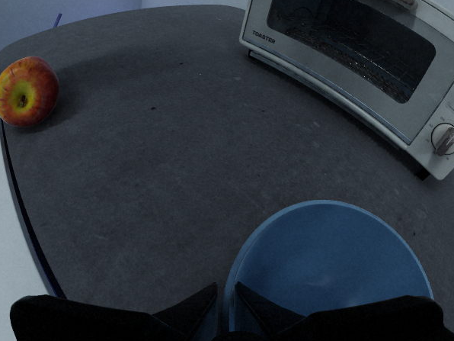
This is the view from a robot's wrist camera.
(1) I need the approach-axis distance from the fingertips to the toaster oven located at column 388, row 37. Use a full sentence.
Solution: Measured along the approach axis, the fingertips are short of the toaster oven located at column 388, row 37 by 0.101 m.
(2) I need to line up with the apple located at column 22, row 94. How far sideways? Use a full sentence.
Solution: I need to move sideways to line up with the apple located at column 22, row 94, and the move is 0.193 m to the left.
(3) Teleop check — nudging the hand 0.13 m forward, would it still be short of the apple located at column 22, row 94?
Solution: No
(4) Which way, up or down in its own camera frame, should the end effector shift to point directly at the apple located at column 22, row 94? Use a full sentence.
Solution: Per the wrist feed, pointing the jaws at the apple located at column 22, row 94 needs a move up.
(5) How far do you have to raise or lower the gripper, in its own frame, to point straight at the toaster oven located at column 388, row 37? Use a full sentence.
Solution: The up/down move of the end effector in its own frame that lines it up with the toaster oven located at column 388, row 37 is 0.215 m up.
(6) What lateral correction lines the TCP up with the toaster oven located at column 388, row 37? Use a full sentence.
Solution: Taken left-right from the claw, the toaster oven located at column 388, row 37 is located 0.179 m to the right.
